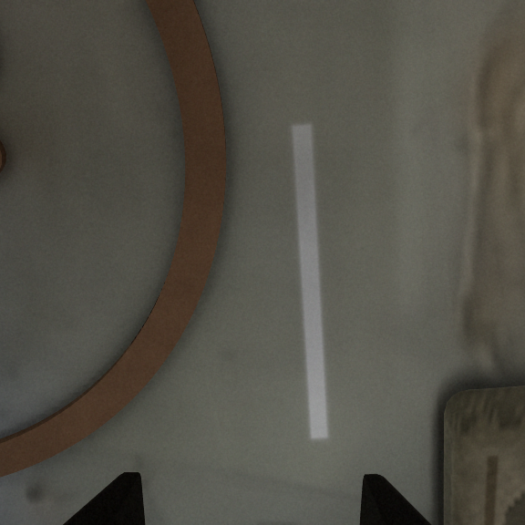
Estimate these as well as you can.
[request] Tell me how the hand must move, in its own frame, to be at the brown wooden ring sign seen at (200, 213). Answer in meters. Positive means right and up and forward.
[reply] [-0.014, 0.029, 0.066]
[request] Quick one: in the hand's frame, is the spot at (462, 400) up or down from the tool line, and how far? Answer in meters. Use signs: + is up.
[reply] -0.021
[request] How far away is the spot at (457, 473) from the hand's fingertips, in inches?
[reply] 3.2
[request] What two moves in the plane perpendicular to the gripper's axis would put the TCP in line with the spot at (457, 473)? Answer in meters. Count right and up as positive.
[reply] [0.051, -0.035]
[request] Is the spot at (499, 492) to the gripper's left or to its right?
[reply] right
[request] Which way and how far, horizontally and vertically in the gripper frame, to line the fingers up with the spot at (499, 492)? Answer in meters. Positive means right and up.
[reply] [0.061, -0.038]
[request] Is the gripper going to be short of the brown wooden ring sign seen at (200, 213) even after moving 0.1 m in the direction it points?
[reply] nope
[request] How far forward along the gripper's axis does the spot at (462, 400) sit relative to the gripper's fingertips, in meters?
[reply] 0.061
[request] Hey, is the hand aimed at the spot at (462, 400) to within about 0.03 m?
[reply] nope
